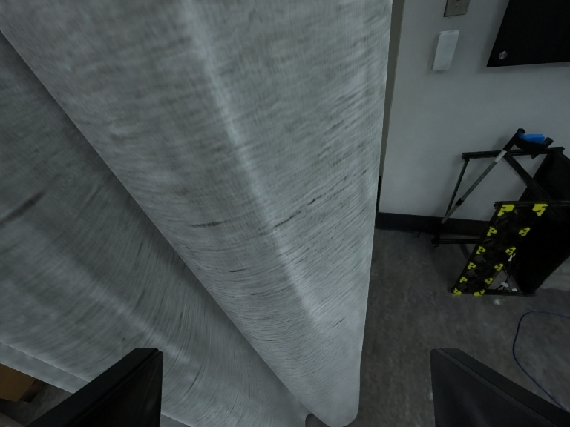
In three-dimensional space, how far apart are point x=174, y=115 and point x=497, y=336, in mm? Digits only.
1605

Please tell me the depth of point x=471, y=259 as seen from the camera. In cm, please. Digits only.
114.2

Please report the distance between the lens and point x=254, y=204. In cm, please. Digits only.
10.5

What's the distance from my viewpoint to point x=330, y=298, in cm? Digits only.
20.6

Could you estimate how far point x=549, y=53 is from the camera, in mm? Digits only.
856

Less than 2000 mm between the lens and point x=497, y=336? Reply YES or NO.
YES.

